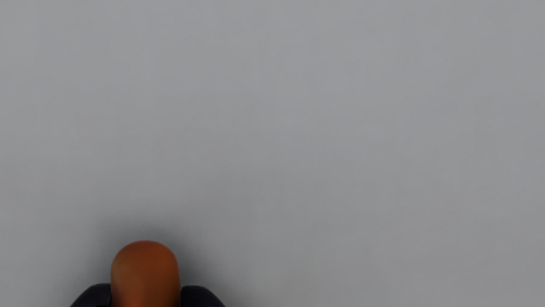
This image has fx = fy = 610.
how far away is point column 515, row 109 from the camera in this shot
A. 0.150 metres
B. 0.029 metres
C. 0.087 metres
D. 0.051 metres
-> A.
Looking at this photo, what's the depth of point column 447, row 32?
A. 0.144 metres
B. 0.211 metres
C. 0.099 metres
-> A.
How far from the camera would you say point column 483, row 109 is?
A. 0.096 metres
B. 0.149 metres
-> B.
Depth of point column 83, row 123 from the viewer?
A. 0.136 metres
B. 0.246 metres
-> A.
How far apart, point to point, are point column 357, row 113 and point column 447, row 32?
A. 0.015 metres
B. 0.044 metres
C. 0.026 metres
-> C.
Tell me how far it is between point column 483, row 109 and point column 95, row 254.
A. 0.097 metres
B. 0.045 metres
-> A.
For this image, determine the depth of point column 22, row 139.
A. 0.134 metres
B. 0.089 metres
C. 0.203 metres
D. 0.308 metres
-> A.
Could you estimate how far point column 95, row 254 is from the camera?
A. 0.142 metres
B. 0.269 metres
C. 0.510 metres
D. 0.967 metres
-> A.
